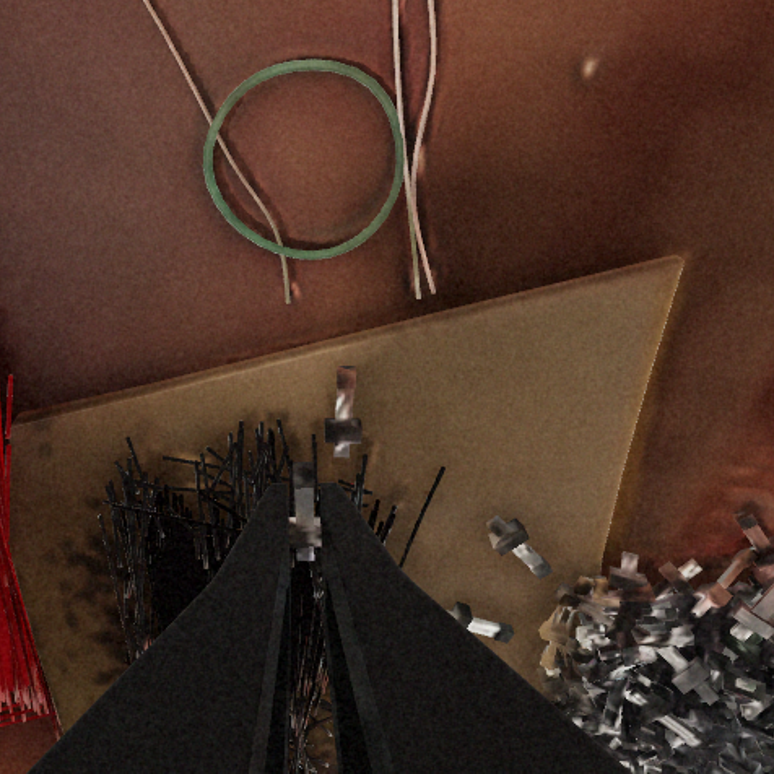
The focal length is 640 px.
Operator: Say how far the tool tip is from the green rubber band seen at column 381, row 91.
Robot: 0.07 m
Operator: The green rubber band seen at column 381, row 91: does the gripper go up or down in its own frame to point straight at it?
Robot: up
